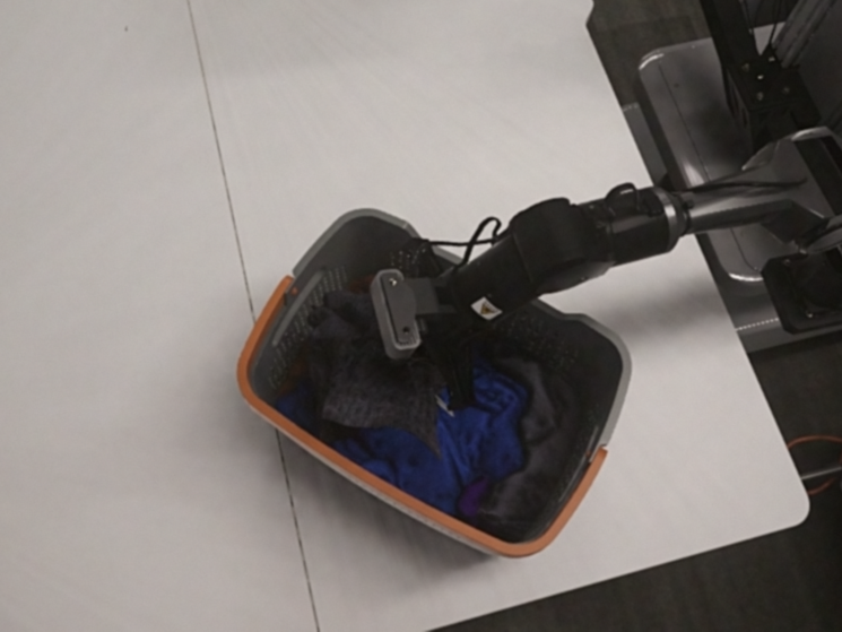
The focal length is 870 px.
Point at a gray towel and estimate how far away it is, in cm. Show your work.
Location: (556, 406)
Edges: (530, 350), (530, 526)
Span in pixels = 526 − 350 = 176 px
Actual span ≈ 20.6 cm
Depth = focal length × actual span / span in pixels = 870 × 20.6 / 176 = 101.8 cm
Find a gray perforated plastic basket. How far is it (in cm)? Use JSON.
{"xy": [584, 363], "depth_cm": 100.5}
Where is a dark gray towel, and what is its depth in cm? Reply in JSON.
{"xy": [384, 400], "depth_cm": 84.1}
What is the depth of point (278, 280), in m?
1.155
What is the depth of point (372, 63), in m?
1.293
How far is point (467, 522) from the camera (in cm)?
100.2
